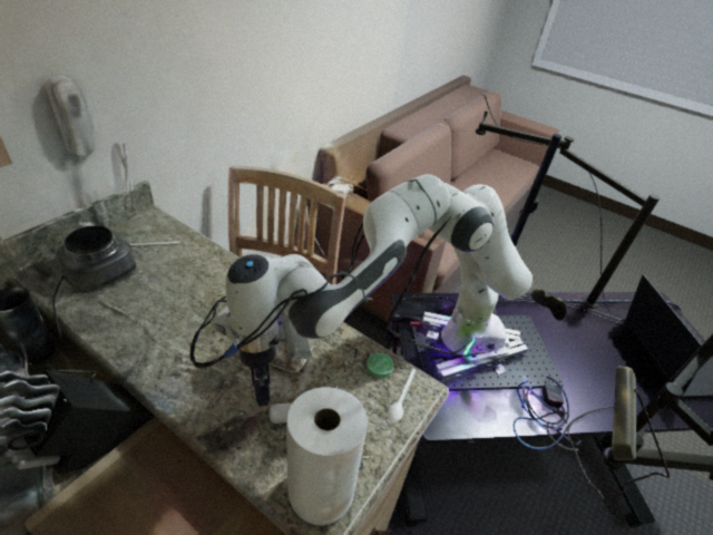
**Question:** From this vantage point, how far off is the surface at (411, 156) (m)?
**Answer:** 2.39

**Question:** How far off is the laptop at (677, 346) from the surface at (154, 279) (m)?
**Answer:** 1.64

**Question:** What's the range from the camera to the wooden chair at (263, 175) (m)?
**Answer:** 1.75

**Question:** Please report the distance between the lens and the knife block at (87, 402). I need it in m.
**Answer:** 0.99

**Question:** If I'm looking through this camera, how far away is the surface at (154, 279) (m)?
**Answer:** 1.37

